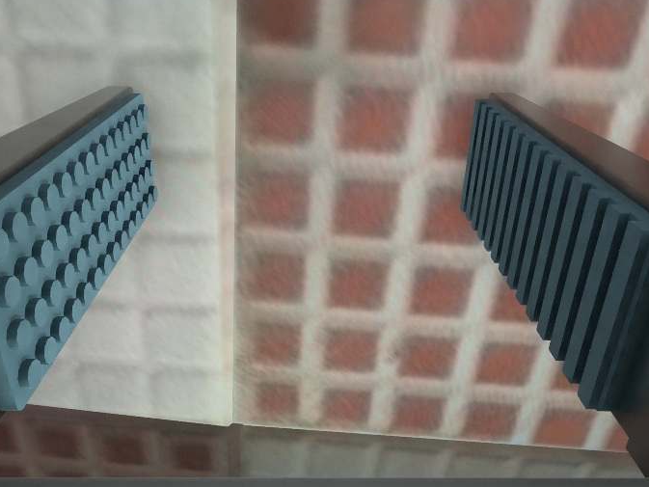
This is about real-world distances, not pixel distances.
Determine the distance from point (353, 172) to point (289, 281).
Around 0.034 m.

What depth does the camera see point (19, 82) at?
0.123 m or so.

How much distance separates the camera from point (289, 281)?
I'd say 0.145 m.

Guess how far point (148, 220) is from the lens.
Depth: 0.137 m.

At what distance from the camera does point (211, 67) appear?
0.119 m or so.

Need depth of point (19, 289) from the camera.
Around 0.057 m.

